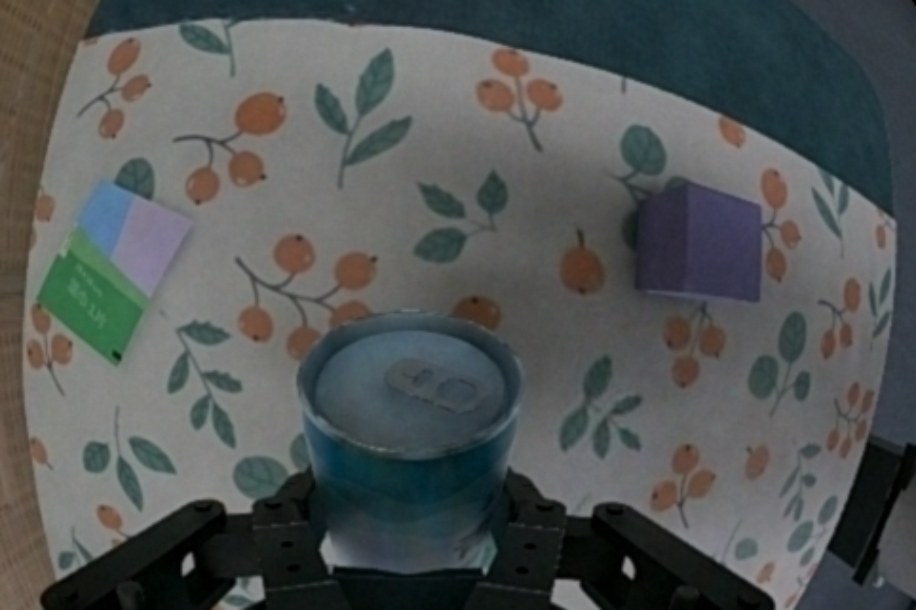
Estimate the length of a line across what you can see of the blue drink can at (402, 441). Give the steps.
True span ≈ 4.8 cm
Endpoints: (305, 441), (514, 441)
Apparent span = 514 − 305 = 209 px
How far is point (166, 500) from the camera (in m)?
0.241
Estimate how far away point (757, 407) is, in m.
0.216
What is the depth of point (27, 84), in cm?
31.0
